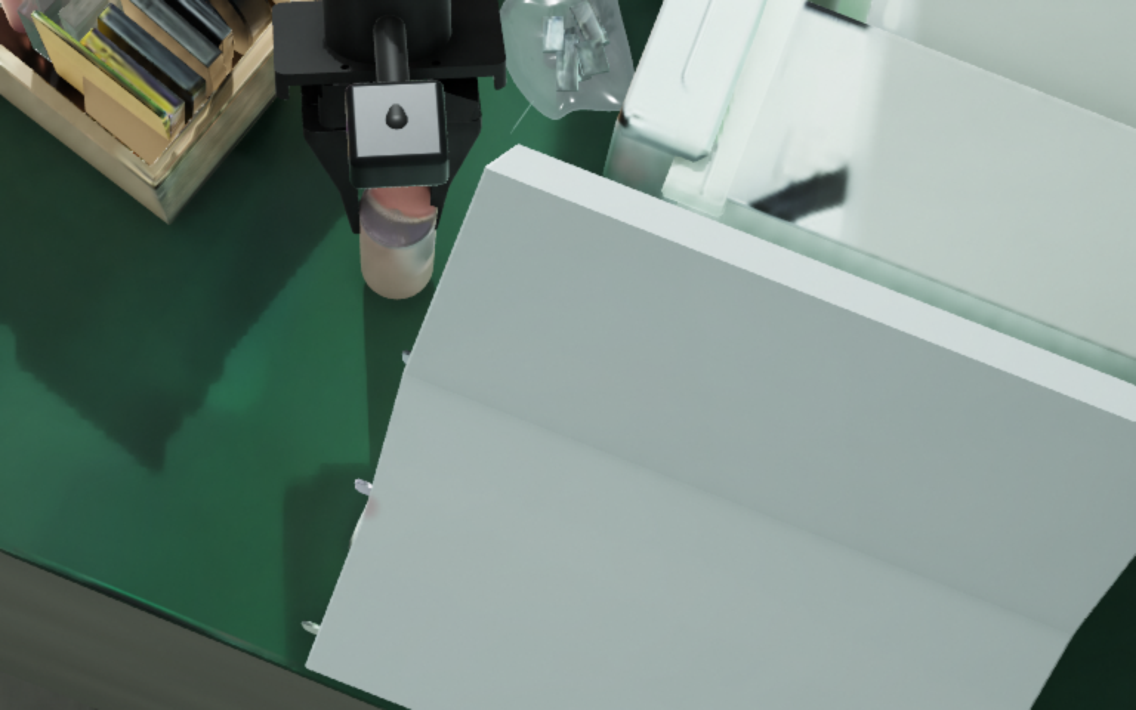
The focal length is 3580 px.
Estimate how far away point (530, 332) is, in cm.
146.5
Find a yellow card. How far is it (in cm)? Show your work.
Location: (53, 37)
Opposite edges: (40, 35), (169, 138)
Size in the image = √((169 − 40)² + (138 − 35)²) = 165 px
Real size ≈ 8.0 cm
Depth = focal length × real size / size in the image = 3580 × 8.0 / 165 = 173.6 cm
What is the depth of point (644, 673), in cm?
162.1
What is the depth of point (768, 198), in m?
1.604
